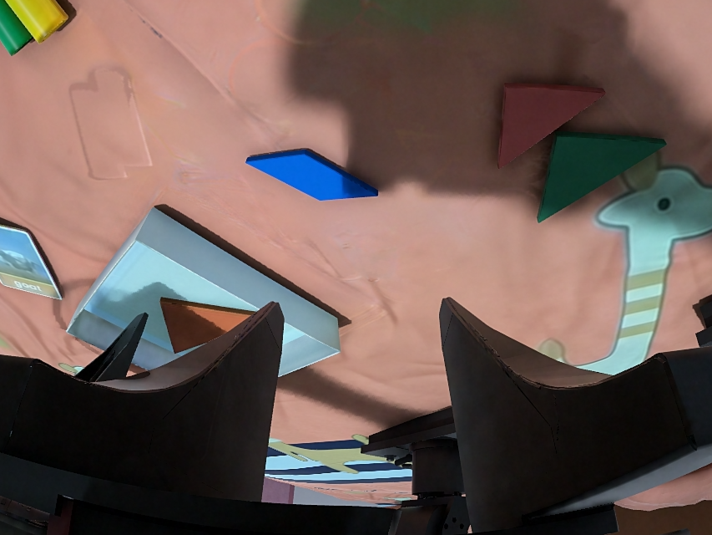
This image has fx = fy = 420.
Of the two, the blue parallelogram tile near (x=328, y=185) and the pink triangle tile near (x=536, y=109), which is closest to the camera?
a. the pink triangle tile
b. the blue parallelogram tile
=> a. the pink triangle tile
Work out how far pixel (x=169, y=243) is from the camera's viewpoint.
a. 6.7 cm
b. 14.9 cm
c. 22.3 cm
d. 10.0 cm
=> c. 22.3 cm
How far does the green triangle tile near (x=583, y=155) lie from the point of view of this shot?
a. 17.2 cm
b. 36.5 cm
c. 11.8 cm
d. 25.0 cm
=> a. 17.2 cm
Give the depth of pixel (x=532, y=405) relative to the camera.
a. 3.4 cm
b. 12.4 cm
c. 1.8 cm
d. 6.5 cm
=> d. 6.5 cm
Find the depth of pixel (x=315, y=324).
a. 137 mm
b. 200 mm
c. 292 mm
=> c. 292 mm
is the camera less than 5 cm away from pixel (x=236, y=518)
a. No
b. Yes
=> b. Yes
